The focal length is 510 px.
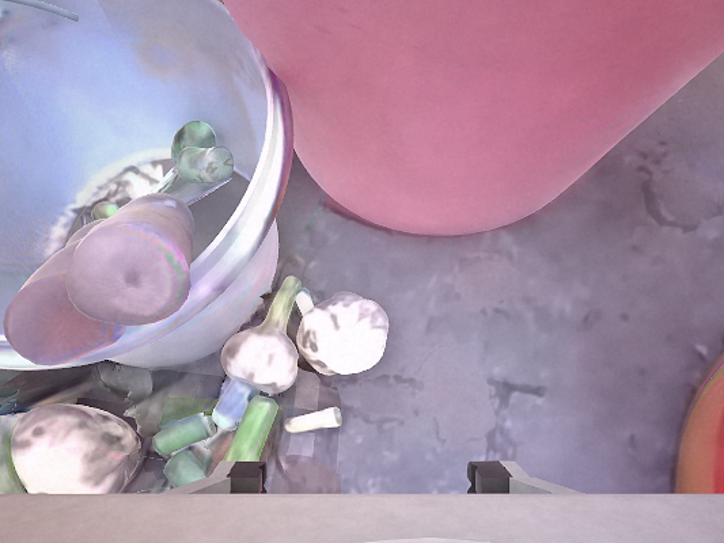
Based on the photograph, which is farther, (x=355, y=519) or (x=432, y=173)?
(x=432, y=173)

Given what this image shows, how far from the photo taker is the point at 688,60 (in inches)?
6.90

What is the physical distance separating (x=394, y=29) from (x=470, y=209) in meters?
0.147

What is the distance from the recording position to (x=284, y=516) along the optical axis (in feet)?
0.340

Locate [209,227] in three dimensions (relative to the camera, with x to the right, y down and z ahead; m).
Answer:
(-0.100, -0.029, 0.330)

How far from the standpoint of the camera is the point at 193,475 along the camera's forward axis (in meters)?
0.264

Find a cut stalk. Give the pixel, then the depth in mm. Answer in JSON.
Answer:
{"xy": [207, 166], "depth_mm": 254}

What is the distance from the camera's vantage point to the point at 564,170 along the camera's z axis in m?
0.254

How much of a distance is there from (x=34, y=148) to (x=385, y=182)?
20.1cm

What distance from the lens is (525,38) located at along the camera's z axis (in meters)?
0.144

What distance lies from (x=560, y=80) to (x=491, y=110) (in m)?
0.025

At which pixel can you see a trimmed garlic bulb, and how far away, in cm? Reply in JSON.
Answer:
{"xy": [337, 331], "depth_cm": 26.8}

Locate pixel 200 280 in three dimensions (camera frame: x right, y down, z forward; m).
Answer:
(-0.059, 0.003, 0.183)

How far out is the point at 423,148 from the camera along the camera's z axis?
21.4cm

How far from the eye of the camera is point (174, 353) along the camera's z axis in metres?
0.265

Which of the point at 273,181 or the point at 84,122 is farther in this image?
the point at 84,122

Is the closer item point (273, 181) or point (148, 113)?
point (273, 181)

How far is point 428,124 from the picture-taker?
0.638 ft

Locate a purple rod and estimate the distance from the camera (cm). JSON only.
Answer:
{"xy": [151, 239], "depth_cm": 12.1}

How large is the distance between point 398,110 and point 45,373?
0.222m
